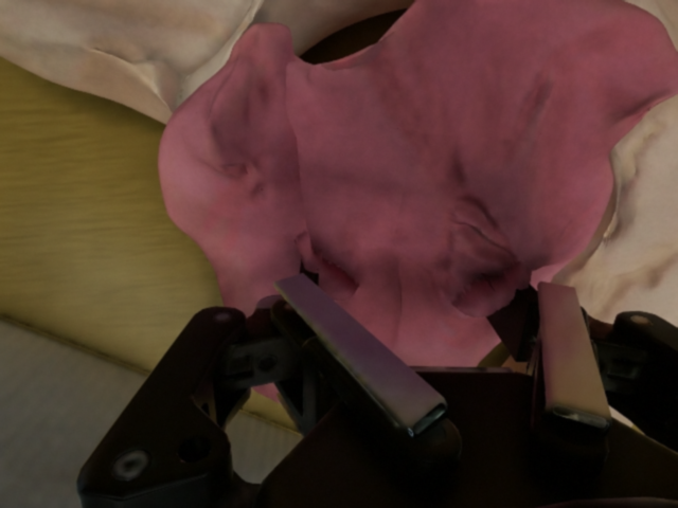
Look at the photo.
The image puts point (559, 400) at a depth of 76 millimeters.
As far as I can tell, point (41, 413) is 183 millimeters from the camera.
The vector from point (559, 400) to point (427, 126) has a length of 84 millimeters.
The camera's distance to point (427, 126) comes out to 129 millimeters.
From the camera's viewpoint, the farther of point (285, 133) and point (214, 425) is point (285, 133).
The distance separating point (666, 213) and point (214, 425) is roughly 173 millimeters.
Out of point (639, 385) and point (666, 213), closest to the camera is point (639, 385).
